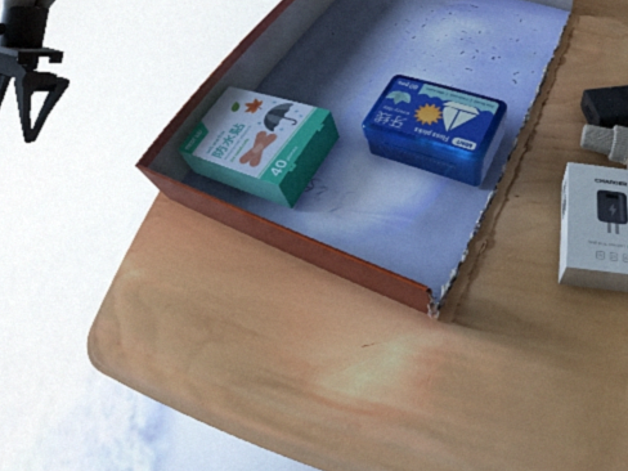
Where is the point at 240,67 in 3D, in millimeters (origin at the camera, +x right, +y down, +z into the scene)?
(-62, -136, 381)

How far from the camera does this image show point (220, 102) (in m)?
0.366

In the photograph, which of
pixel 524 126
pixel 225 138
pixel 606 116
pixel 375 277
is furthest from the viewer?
pixel 225 138

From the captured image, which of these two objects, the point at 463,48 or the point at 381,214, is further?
the point at 463,48

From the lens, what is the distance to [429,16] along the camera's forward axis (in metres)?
0.402

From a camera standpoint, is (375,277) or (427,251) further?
(427,251)

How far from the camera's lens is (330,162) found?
1.131 ft

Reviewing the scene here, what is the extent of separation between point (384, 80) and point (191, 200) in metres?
0.176

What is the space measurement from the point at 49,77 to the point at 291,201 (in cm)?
32.8

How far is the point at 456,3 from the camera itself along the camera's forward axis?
15.88 inches

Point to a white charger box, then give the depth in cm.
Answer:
(619, 214), 24.3 cm

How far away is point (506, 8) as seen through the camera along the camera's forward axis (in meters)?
0.385

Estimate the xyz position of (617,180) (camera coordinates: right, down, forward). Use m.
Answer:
(0.181, -0.034, 0.253)

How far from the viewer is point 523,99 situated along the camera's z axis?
1.078ft

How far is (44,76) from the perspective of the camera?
1.460 feet

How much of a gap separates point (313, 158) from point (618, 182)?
0.657ft

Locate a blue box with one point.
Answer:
(472, 129)

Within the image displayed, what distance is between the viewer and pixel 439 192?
309 millimetres

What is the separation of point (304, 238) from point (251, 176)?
0.079m
